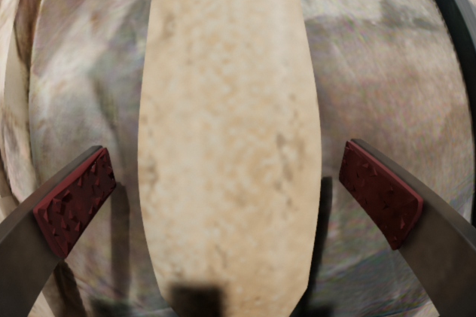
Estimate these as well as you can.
### Is the point at (299, 35) at a distance of less than 3.2 cm from the tips of the gripper fingers?
no

### L/R offset to the point at (16, 41) from the tips? Round it.
13 cm to the left

### how much to nudge the hand left or right for the point at (295, 4)
Round it.
3 cm to the right

### How far forward must the end effector still travel before its fingertips come level with the point at (16, 41)? Round it.
around 3 cm

### Suppose you drive the end effector forward by 4 cm. Would you still come up short of the point at (295, 4)?
no

